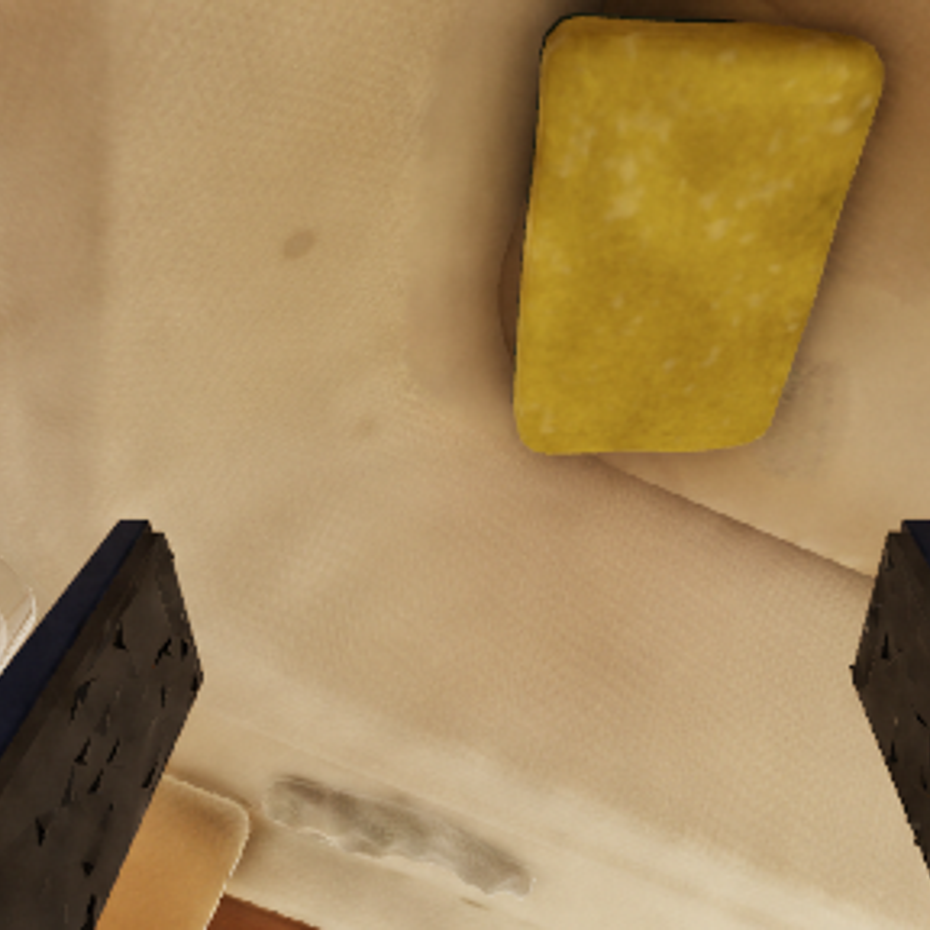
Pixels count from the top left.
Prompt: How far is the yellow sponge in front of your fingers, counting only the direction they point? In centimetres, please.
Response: Roughly 12.2 cm.

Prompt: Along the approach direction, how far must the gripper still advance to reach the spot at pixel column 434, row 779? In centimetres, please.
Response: Roughly 8.8 cm.

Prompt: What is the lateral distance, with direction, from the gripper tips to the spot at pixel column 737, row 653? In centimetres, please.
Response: Right: 6.5 cm.

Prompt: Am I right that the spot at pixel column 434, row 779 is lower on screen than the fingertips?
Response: Yes.

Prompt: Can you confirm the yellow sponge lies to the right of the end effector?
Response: Yes.

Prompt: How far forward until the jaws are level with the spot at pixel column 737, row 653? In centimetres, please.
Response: Roughly 12.6 cm.

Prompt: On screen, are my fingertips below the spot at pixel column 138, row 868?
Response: No.

